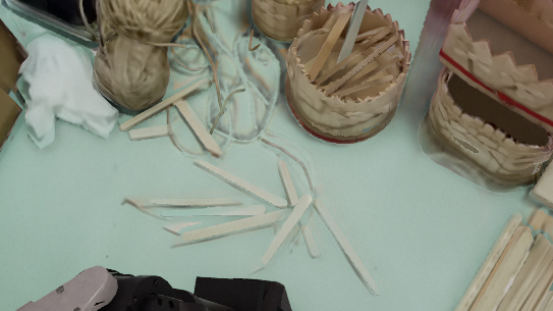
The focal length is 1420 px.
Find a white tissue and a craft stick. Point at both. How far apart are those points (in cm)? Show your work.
White tissue: pixel (52, 72), depth ≈ 126.9 cm
Craft stick: pixel (290, 189), depth ≈ 124.9 cm
Gap in the image plane ≈ 23.7 cm
Depth gap = 126.9 - 124.9 = 2.0 cm
Distance = √(gap in the image plane² + depth gap²) = √(23.7² + 2.0²) = 23.8 cm
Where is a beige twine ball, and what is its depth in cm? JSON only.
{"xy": [144, 60], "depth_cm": 122.3}
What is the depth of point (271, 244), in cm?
124.0
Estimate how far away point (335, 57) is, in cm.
127.6
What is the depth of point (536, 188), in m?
1.23
